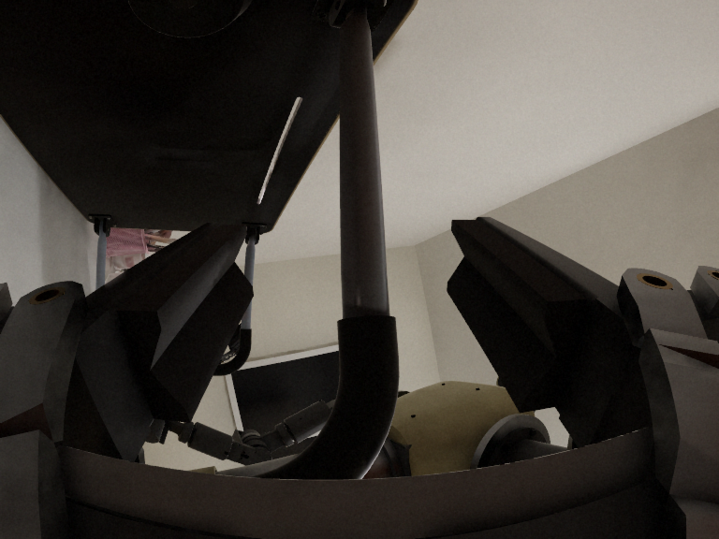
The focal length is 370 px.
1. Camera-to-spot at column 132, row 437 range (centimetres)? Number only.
4.7
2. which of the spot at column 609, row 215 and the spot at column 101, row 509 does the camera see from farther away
spot at column 609, row 215
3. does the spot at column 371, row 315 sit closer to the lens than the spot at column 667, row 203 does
yes
